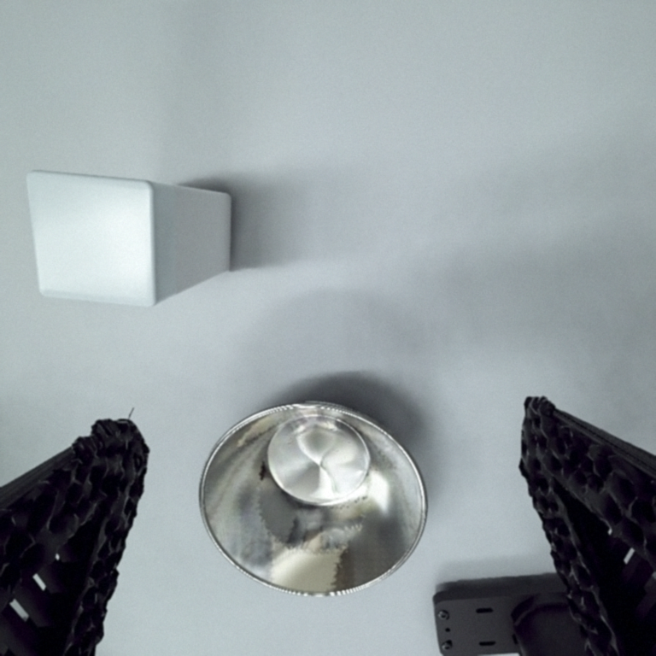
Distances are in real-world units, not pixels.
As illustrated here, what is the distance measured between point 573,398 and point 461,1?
301 mm

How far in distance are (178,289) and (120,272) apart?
0.03 m

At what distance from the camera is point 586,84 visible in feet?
0.89

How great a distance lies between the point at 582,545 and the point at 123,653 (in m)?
0.55

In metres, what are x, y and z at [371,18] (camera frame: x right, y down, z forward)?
(0.028, -0.204, 0.267)

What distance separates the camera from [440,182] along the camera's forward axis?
29.2 cm

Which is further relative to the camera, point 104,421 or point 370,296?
point 370,296

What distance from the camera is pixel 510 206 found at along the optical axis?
29.4 cm

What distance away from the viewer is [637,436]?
0.34 meters

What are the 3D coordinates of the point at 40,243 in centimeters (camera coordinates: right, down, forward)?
(-13.6, -4.0, 19.2)

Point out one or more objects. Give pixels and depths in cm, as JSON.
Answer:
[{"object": "rectangular box", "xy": [116, 266], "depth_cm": 19.3}, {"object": "metal bowl", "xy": [285, 489], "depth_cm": 36.9}]

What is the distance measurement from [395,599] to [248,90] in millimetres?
465

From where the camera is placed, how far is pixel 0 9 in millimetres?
277

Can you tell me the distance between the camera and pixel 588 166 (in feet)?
0.93

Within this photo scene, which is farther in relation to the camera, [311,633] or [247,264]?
[311,633]

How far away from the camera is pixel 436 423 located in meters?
0.34

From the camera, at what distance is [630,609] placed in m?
0.07

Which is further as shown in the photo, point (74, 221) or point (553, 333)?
point (553, 333)
